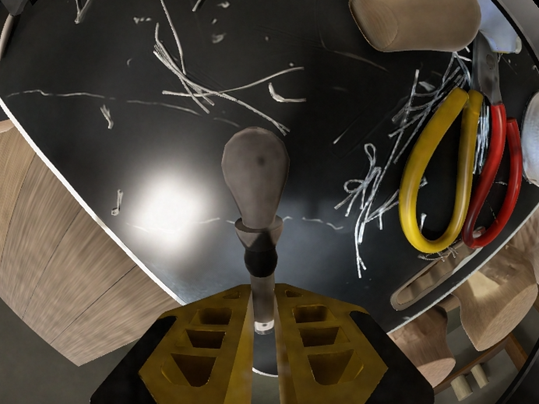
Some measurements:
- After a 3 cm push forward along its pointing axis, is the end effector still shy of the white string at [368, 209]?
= yes
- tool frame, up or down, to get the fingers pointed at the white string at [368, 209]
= up
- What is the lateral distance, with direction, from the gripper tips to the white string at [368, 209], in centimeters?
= right 6.2
